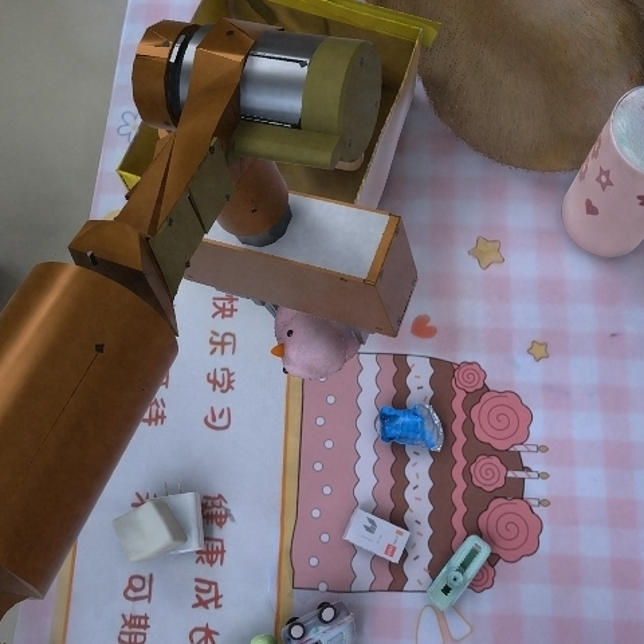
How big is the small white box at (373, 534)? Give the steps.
Physical size ≈ 5.2 cm
Endpoints: (348, 522), (403, 548)
Apparent size = √((403 - 348)² + (548 - 522)²) = 61 px
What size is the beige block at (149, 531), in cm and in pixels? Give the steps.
Physical size ≈ 5.0 cm
Endpoints: (122, 545), (175, 518)
Apparent size = √((175 - 122)² + (545 - 518)²) = 59 px
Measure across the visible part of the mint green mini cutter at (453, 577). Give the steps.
Physical size ≈ 6.8 cm
Endpoints: (434, 604), (482, 540)
Apparent size = √((482 - 434)² + (604 - 540)²) = 80 px
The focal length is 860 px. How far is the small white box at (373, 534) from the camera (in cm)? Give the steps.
Depth = focal length × physical size / apparent size = 860 × 5.2 / 61 = 73.3 cm
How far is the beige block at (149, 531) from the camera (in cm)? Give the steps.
Depth = focal length × physical size / apparent size = 860 × 5.0 / 59 = 72.9 cm
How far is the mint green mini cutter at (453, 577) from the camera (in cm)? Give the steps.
Depth = focal length × physical size / apparent size = 860 × 6.8 / 80 = 73.1 cm
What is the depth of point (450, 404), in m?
0.79
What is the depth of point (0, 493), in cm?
24.3
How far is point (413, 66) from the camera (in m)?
0.80
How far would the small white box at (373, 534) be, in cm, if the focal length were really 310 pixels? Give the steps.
Depth = focal length × physical size / apparent size = 310 × 5.2 / 61 = 26.4 cm
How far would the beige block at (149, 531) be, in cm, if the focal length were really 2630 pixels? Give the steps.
Depth = focal length × physical size / apparent size = 2630 × 5.0 / 59 = 222.9 cm
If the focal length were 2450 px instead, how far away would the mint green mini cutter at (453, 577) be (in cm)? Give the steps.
Depth = focal length × physical size / apparent size = 2450 × 6.8 / 80 = 208.2 cm
